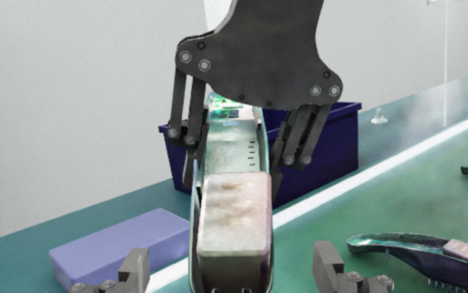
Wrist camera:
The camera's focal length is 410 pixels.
How much higher or lower than the tool line is the point at <201, 167>, as seen by the wrist camera?
Answer:
0.8 inches up
what correction lines the end effector up with the point at <312, 85>? horizontal and vertical
Answer:
1.7 inches right / 2.7 inches up
how much distance between gripper fingers and the point at <193, 227>
Answer:
approx. 1.1 inches
If we only count the gripper's forward direction, how far is the point at <201, 167> from the fingertips?
Answer:
approx. 3.0 inches
